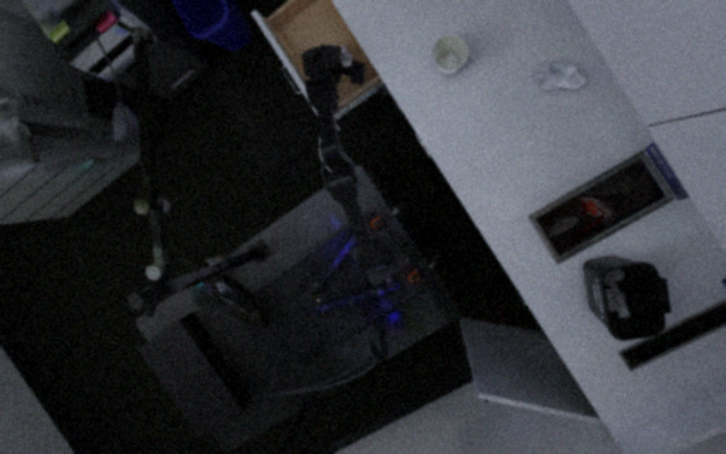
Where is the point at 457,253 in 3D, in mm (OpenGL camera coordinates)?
(479, -133, -2043)

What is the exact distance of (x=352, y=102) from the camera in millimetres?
1308

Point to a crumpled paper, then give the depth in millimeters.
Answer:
(555, 71), 1076 millimeters

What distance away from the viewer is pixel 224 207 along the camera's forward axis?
2200mm

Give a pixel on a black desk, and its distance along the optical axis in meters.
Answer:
(302, 288), 1.357 meters

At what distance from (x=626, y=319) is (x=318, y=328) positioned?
912mm

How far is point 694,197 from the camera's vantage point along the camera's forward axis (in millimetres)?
667

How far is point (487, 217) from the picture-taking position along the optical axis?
117.3 centimetres

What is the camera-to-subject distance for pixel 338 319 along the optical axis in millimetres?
1353

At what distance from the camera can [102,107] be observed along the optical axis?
1947 millimetres

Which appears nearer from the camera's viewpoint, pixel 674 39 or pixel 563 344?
pixel 674 39

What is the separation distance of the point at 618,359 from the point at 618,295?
24.3cm

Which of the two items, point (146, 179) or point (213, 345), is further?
point (213, 345)

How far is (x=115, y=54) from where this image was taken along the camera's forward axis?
1563 millimetres

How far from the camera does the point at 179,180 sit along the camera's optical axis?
2.22 meters

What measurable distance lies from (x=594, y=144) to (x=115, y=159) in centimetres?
208.9

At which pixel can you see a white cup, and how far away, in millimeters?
(450,58), 1123 millimeters

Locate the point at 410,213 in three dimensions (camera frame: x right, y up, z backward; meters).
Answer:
(0.243, 0.069, -2.053)

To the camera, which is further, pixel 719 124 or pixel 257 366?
pixel 257 366

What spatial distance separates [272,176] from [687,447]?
75.46 inches
